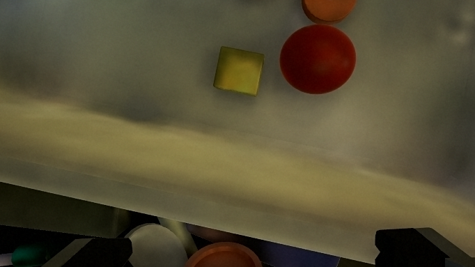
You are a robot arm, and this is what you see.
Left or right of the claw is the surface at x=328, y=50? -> right
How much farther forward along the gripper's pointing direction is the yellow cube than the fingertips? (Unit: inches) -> ~4.2 inches
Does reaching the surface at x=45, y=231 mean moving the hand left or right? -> left
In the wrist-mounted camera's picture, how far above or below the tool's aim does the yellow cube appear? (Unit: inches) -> up 2.6 inches
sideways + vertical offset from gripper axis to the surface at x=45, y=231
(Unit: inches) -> left 6.2 inches, down 2.2 inches
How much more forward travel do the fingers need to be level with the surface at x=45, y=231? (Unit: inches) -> ~4.8 inches
